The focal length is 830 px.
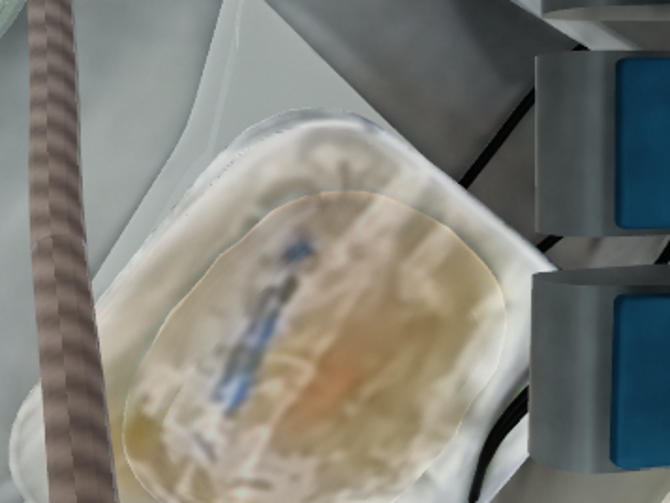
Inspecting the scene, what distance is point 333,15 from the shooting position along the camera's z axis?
0.26 m

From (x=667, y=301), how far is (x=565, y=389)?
0.056 ft

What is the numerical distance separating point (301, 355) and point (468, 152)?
9.8 centimetres

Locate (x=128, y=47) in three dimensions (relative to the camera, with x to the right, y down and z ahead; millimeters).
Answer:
(-62, -62, 253)

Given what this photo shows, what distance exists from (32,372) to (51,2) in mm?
241

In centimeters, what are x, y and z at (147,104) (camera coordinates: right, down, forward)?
(-5.8, -4.6, 26.1)

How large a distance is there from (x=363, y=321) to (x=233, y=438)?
0.169ft

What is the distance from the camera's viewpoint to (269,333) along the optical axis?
0.812ft

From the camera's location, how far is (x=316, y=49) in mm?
267

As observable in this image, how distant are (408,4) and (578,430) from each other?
0.632ft

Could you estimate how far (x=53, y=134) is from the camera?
2.43 inches

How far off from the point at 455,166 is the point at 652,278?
189 mm

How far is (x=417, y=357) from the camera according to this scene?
26.2 centimetres

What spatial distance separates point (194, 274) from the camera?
0.805ft

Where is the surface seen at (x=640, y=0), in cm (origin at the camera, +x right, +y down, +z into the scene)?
(4.0, -3.3, 10.6)

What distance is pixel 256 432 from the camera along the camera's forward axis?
0.26 metres

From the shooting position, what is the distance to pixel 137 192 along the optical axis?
0.27 metres

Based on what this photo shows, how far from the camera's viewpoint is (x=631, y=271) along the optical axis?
118 millimetres
